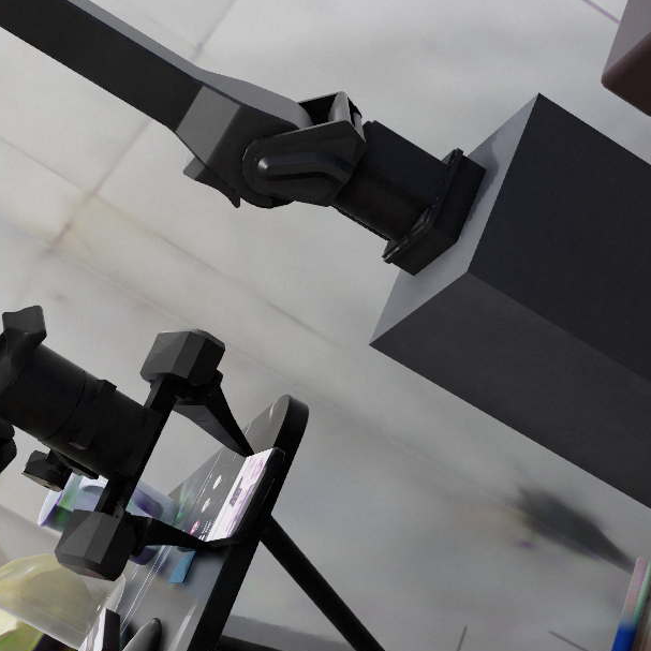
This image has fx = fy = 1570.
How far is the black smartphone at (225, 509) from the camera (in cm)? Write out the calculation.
Real size ≈ 7.3 cm
Edges: (208, 544), (253, 454)
Size in pixels = sqrt((253 - 208)^2 + (544 - 454)^2) = 101 px
Distance = focal length * real size / size in pixels = 1570 * 7.3 / 101 = 113.5 cm
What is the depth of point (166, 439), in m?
1.765
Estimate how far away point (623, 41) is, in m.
0.700
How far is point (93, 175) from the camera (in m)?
1.631
